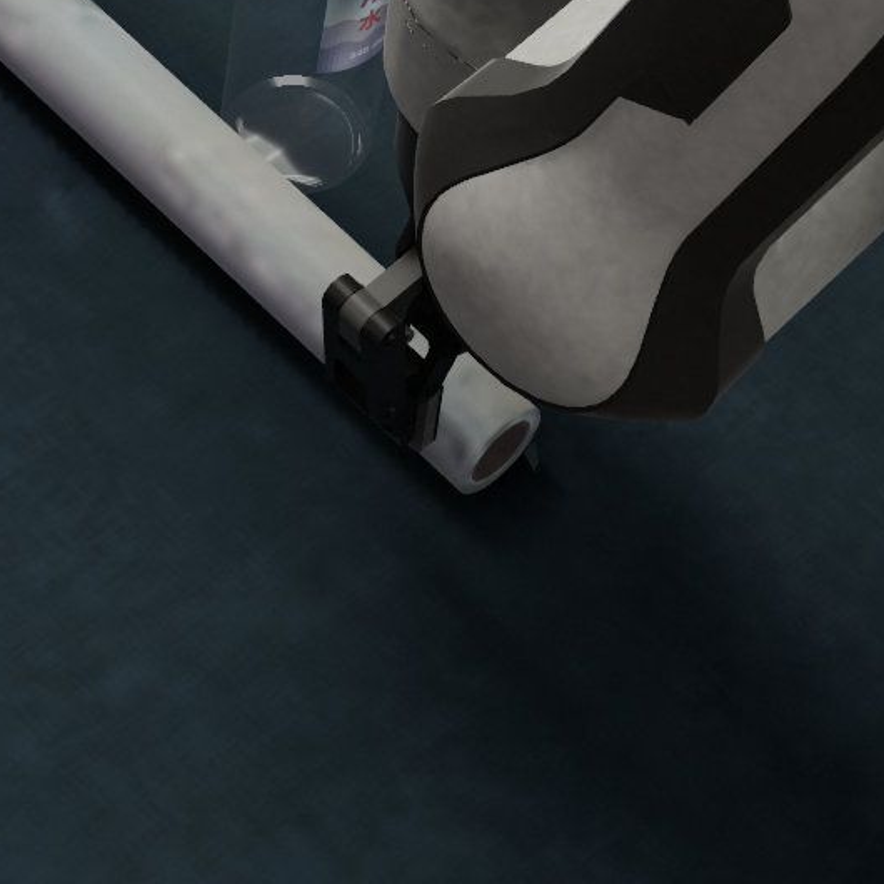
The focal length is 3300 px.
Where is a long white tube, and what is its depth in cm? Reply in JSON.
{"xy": [137, 119], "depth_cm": 116.4}
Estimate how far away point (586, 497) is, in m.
1.14
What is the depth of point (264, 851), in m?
1.06
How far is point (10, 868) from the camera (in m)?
1.05
